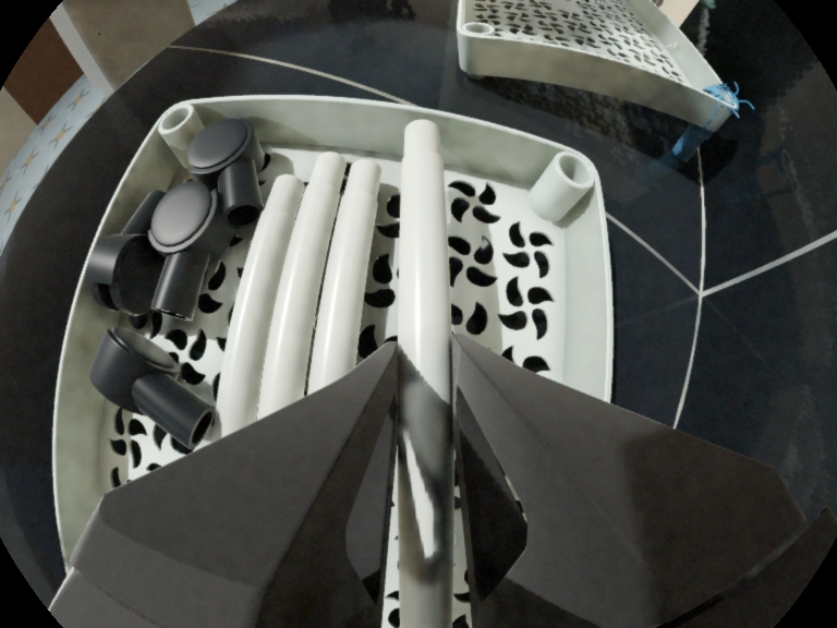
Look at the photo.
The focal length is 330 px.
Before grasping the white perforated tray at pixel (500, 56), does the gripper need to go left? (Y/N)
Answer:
N.
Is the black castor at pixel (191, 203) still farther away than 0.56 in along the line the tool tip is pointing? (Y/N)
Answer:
Y.
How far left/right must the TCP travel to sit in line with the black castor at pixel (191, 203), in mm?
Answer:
left 87
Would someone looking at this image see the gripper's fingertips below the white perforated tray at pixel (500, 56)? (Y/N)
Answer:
Y.
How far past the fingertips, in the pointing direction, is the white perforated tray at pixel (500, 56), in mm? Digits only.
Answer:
124
